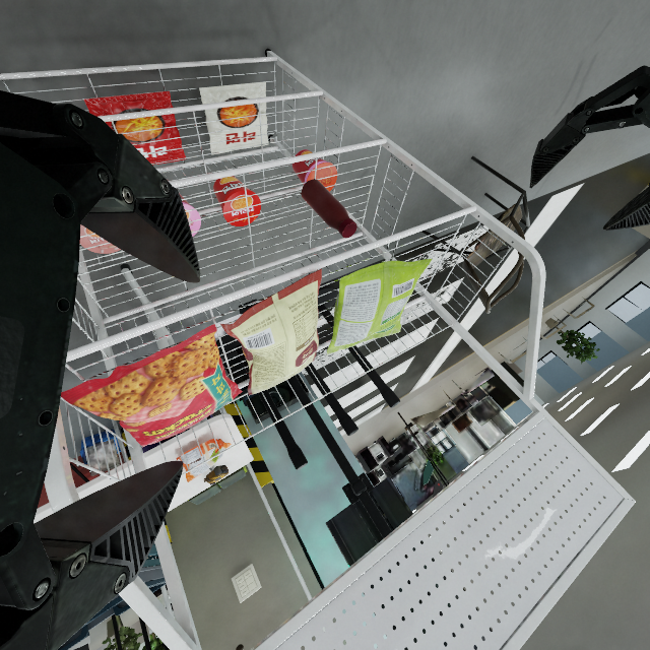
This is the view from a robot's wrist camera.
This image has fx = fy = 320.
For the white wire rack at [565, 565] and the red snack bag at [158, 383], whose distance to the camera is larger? the white wire rack
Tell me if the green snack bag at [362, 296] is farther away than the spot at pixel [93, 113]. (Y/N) N
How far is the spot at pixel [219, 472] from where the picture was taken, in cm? 116.0 centimetres
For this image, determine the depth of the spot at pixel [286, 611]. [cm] 159.4 centimetres
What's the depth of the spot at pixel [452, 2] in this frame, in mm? 1161 millimetres
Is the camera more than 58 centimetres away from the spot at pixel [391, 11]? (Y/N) Y
